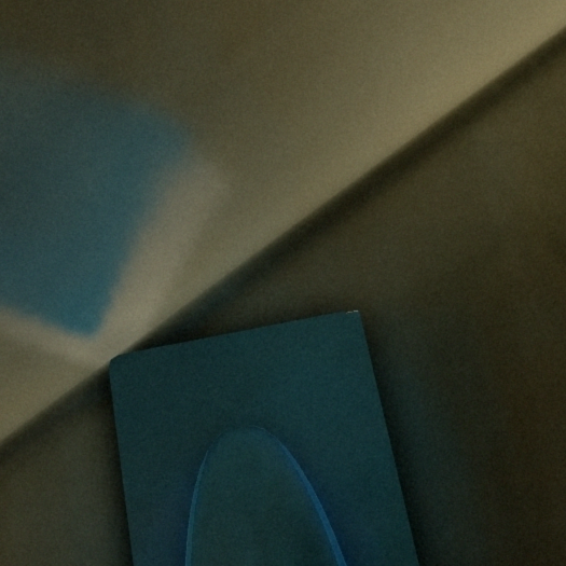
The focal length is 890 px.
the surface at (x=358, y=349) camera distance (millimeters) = 117
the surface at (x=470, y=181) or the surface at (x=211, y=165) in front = surface at (x=211, y=165)
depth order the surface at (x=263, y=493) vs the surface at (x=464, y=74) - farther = surface at (x=464, y=74)
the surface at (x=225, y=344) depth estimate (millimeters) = 118
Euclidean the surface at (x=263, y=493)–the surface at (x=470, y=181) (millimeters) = 67
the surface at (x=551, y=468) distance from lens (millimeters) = 131
